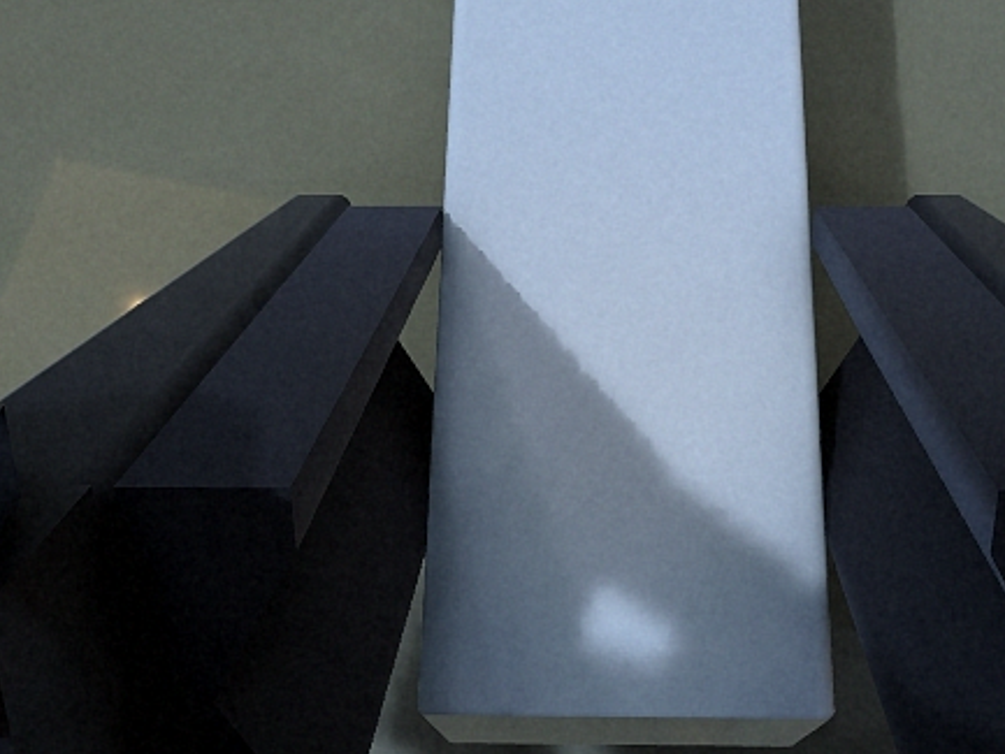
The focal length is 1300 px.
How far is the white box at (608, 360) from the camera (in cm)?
9.9
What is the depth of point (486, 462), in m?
0.097
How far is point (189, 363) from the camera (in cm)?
6.7
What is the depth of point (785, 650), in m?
0.093
